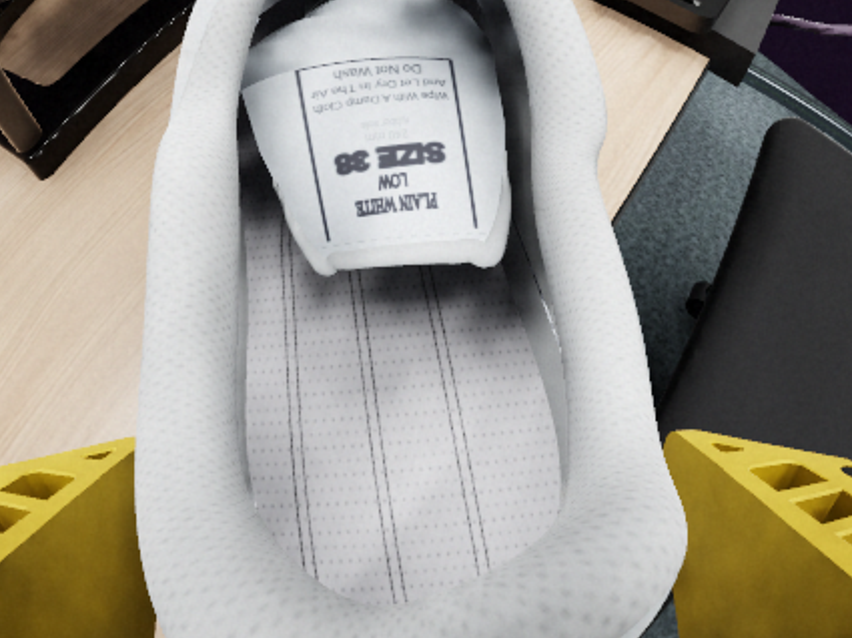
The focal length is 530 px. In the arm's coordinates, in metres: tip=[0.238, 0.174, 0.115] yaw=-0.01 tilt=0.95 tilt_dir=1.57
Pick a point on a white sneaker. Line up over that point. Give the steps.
White sneaker: pixel (399, 362)
Where the gripper would land: (415, 475)
Gap right in the image ≈ -0.004 m
Gap up in the image ≈ 0.027 m
Image right, in the arm's axes = (cos(yaw), sin(yaw)) = (cos(-0.01), sin(-0.01)) = (1.000, -0.010)
Image up, in the arm's axes = (-sin(yaw), cos(yaw)) = (0.010, 1.000)
Move = gap right × image right + gap up × image up = -0.004 × (1.000, -0.010) + 0.027 × (0.010, 1.000) = (-0.004, 0.027) m
Goal = tip + move = (0.238, 0.174) + (-0.004, 0.027) = (0.234, 0.201) m
Distance to move = √((-0.004)² + 0.027²) = 0.027 m
Lined up to begin with (within 0.02 m)? 0.027 ≥ 0.02, so no
